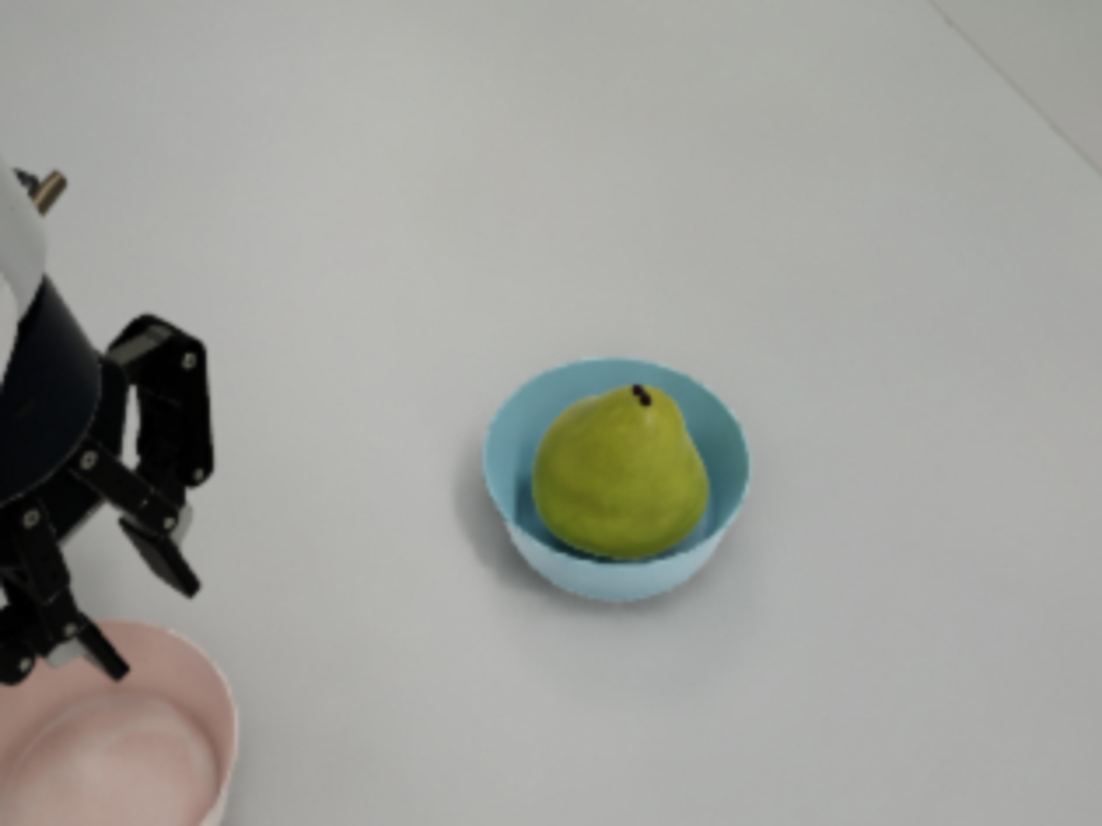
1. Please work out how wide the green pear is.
About 76 mm.
